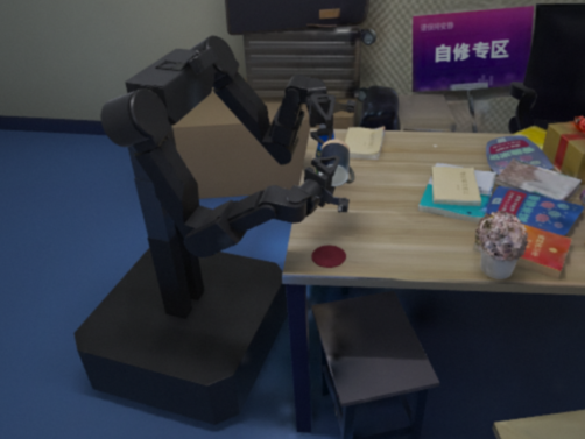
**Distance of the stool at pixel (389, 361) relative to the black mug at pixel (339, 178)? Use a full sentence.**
The direct distance between the black mug at pixel (339, 178) and the stool at pixel (389, 361) works out to 0.55 meters.

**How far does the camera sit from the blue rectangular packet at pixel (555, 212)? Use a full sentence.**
From where the picture was taken, the blue rectangular packet at pixel (555, 212) is about 1.53 meters away.

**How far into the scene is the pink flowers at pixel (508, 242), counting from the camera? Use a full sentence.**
Looking through the camera, the pink flowers at pixel (508, 242) is about 1.27 meters away.

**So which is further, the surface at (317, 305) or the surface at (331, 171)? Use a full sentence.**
Between the surface at (317, 305) and the surface at (331, 171), the one lying at greater depth is the surface at (317, 305).

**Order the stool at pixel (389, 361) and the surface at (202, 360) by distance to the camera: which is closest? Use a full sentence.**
Checking the stool at pixel (389, 361) against the surface at (202, 360), the one with less depth is the stool at pixel (389, 361).

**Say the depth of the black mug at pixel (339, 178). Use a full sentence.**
The distance from the camera to the black mug at pixel (339, 178) is 1.45 meters.

